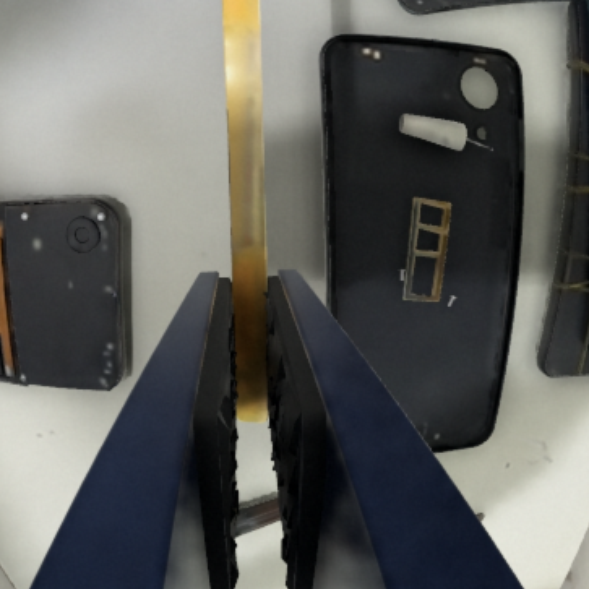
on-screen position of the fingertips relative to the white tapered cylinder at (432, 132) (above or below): Below.
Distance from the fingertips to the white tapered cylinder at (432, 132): 10.3 centimeters.
